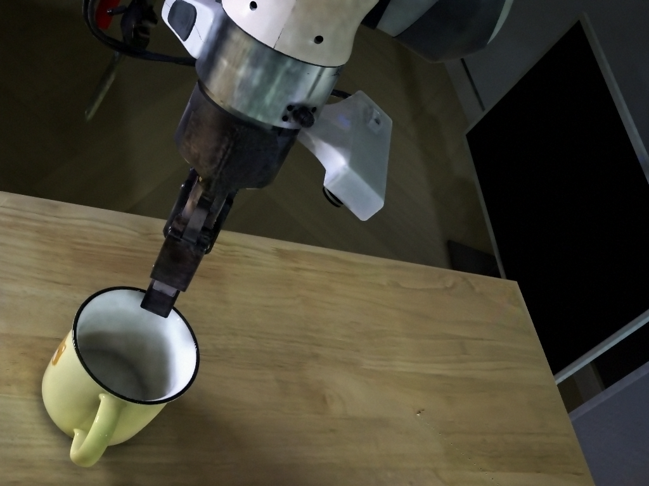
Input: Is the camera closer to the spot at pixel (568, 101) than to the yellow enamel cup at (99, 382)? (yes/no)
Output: No.
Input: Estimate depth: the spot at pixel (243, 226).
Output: 198 centimetres.
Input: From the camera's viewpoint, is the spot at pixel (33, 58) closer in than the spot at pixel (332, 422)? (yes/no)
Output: No.
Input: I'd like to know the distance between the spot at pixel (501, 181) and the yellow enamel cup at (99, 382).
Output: 165 centimetres.
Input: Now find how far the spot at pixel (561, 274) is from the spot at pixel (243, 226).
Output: 64 centimetres.
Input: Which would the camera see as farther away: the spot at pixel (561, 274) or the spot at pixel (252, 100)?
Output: The spot at pixel (561, 274).
